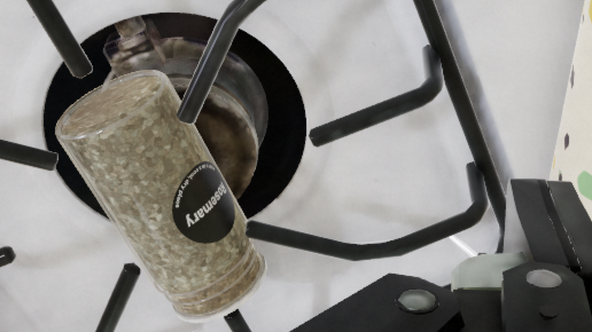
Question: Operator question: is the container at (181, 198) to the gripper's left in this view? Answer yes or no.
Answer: yes

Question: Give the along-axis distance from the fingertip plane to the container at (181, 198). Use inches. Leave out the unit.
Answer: 4.9

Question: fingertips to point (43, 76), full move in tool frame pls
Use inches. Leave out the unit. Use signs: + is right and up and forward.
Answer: [-6.2, -0.7, 6.5]

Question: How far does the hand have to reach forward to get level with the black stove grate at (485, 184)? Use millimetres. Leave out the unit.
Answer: 175

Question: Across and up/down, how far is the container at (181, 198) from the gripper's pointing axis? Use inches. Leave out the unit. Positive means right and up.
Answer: [-3.9, -1.9]

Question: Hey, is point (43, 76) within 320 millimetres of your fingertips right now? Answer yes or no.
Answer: yes

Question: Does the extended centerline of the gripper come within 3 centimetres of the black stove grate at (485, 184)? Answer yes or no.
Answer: no

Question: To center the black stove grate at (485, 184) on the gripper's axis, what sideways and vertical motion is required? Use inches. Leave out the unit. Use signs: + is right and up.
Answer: [0.5, -2.6]

